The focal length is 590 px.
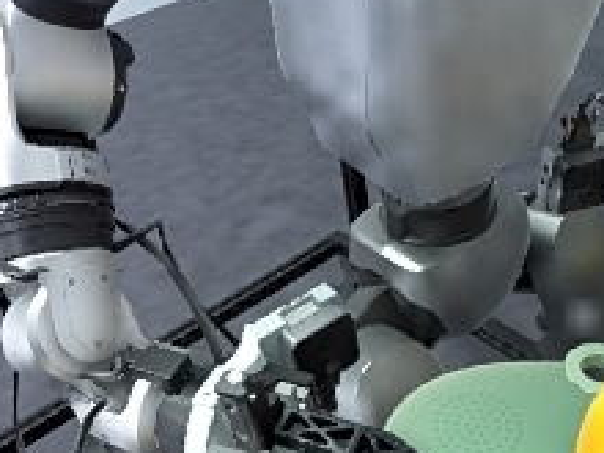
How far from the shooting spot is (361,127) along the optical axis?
0.341m

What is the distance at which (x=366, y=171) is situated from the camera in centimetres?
39.8

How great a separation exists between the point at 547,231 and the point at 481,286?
4.05 inches

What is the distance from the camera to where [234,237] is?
6.250ft

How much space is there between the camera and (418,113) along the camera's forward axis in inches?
12.58

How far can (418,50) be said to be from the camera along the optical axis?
29.3cm

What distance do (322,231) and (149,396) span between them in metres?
1.567

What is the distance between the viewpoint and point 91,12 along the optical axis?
0.305m

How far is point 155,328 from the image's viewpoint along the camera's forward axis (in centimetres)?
160.4

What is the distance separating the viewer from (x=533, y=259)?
51.9 centimetres

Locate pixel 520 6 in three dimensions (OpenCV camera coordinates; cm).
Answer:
(10.8, -10.5, 29.7)

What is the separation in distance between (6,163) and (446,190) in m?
0.247

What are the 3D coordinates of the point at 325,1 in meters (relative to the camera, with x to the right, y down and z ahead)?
(0.013, -0.110, 0.308)

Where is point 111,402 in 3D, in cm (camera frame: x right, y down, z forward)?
(-9.6, 9.0, 29.4)

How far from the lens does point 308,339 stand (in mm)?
304
